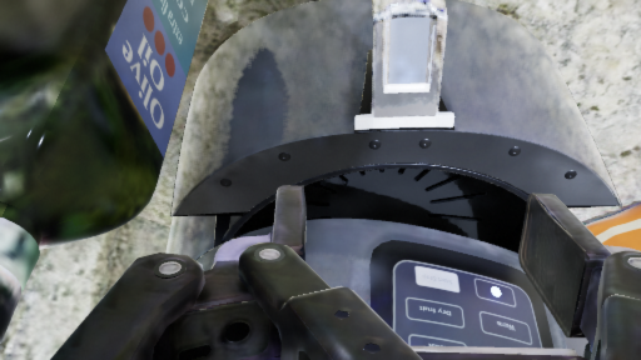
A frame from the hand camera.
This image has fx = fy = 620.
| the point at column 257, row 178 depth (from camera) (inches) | 12.4 |
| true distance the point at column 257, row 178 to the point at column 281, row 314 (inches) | 8.5 |
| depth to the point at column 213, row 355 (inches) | 4.7 |
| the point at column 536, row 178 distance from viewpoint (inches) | 12.4 |
